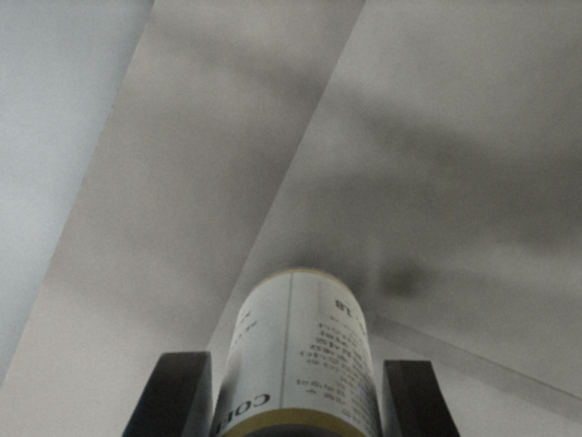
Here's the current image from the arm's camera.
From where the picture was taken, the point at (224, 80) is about 6 inches away.
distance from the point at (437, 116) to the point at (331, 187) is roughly 1 inch
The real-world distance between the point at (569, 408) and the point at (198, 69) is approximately 4 inches.
